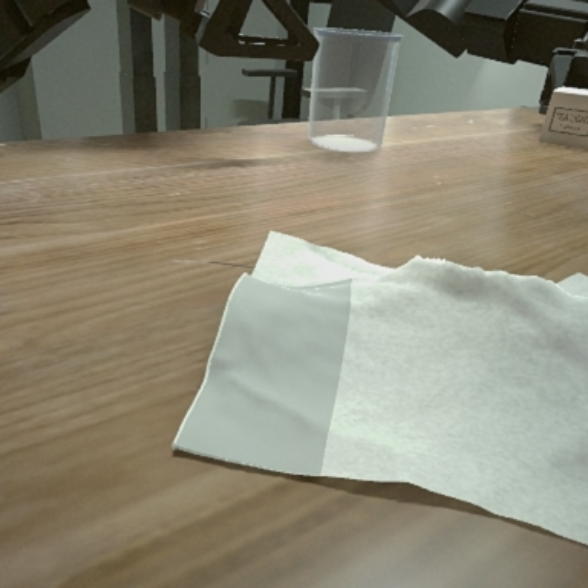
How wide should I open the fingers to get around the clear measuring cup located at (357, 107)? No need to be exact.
Roughly 7 cm.
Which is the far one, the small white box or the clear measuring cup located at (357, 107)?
The small white box.
